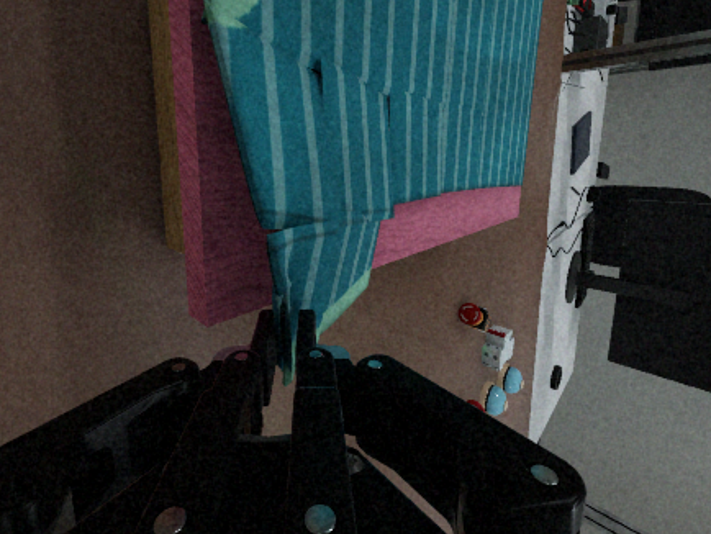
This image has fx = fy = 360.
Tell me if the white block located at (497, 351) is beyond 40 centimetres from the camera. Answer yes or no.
yes

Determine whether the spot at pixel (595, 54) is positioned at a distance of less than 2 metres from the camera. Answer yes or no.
yes

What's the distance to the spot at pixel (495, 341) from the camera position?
Roughly 80.1 centimetres.

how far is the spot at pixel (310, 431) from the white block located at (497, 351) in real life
Just about 76.9 centimetres.

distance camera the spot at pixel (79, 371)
Depth: 21.4 centimetres.

